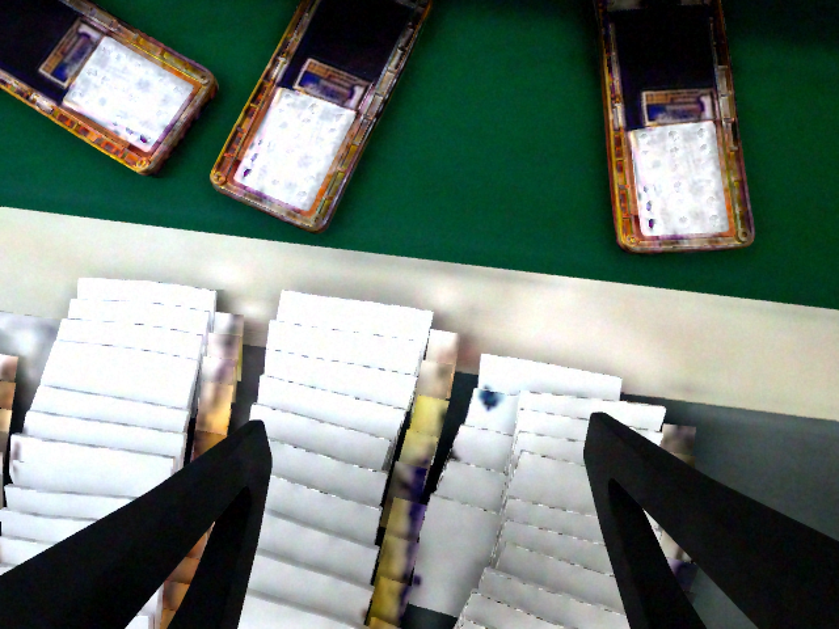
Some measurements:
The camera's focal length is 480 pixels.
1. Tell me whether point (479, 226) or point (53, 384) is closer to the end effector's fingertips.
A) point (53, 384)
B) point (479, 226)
B)
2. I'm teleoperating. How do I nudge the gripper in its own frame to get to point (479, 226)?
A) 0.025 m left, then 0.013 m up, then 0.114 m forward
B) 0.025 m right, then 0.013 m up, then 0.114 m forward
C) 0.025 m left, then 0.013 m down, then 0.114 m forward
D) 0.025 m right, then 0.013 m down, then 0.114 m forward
B)
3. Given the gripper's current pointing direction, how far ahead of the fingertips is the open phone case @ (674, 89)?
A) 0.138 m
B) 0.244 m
A)
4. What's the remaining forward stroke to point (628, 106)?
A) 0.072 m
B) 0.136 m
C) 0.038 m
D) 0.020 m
B)
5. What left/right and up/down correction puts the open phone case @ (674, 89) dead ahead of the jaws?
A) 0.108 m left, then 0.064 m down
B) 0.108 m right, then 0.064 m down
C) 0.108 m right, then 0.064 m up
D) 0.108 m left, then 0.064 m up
C)
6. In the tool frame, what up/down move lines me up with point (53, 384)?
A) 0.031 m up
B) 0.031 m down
B)
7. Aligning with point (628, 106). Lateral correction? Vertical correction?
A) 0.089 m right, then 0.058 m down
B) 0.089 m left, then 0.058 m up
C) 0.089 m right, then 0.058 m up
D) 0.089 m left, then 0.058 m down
C)
